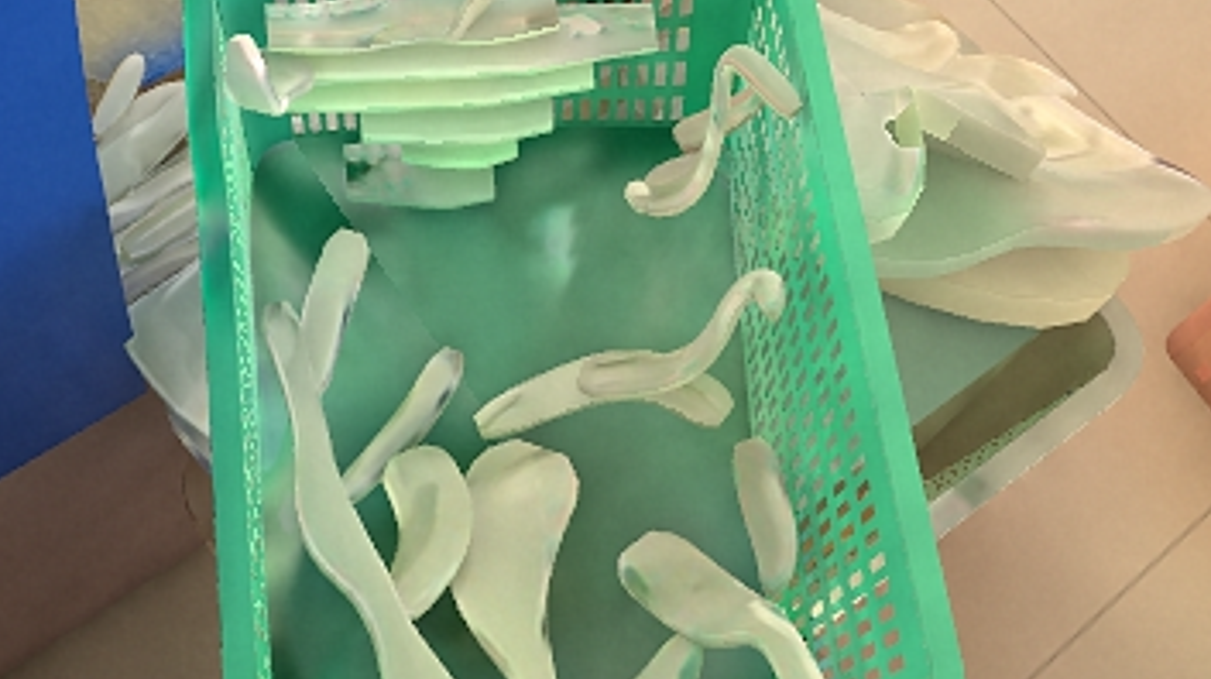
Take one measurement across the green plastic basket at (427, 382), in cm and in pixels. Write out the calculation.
Physical size ≈ 40.1 cm
Edges: (206, 373), (888, 331)
Apparent size = √((888 − 206)² + (373 − 331)²) = 683 px
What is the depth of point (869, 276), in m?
1.119
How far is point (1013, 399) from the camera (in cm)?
160.3
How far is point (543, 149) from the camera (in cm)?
142.3
